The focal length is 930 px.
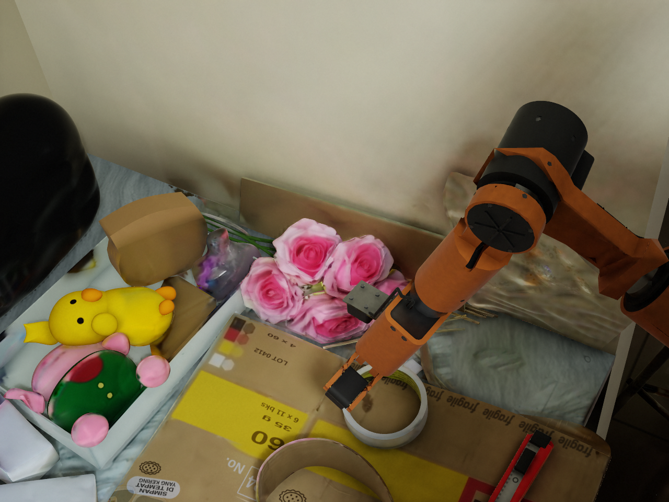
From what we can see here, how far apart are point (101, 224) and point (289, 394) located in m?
0.31

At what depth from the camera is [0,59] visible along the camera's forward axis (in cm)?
121.8

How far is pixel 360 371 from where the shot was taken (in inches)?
40.71

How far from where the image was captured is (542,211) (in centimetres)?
59.6

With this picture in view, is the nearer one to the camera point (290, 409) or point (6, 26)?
point (290, 409)

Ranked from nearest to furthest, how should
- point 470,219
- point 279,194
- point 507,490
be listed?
1. point 470,219
2. point 507,490
3. point 279,194

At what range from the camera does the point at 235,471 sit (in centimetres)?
100.8

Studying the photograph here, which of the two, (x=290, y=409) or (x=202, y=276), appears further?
(x=202, y=276)

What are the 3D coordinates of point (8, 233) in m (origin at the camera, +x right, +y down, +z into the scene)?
(-0.385, -0.021, 1.098)

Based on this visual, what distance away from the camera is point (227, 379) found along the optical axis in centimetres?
108.0

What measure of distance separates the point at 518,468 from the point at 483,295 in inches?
8.34

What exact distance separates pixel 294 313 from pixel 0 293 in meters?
0.35

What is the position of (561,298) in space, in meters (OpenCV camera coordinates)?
(0.248, 0.052, 1.017)

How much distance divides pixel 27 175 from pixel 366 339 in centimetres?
54.6

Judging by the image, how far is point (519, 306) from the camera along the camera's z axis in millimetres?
1063

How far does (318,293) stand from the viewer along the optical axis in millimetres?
1104

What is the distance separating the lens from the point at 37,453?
94.8 centimetres
